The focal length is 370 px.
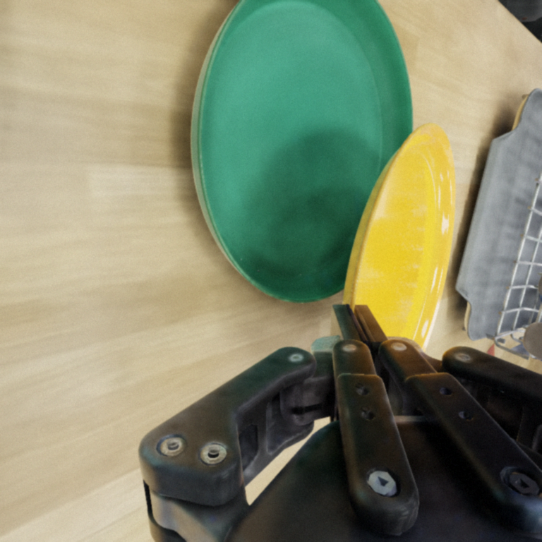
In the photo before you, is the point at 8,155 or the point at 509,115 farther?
the point at 509,115

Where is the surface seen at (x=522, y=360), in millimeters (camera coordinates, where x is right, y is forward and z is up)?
(554, 823, -197)

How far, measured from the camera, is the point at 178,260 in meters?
0.195

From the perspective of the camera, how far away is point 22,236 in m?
0.147

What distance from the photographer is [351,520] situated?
0.068m

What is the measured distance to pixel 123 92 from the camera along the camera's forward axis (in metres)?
0.159

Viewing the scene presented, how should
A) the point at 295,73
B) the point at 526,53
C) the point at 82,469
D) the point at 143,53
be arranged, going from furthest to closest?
the point at 526,53 → the point at 295,73 → the point at 82,469 → the point at 143,53

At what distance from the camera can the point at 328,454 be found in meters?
0.083

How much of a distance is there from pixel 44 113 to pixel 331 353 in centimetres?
14.0

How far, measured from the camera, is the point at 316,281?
26.2 cm

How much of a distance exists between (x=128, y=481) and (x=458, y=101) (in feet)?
1.343

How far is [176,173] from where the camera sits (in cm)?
18.4

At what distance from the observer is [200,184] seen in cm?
17.1

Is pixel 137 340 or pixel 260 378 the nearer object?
pixel 260 378

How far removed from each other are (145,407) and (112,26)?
18.0 cm

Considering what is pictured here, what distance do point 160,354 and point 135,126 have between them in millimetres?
114

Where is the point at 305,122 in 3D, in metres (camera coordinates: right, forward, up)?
(0.021, 0.229, 0.091)
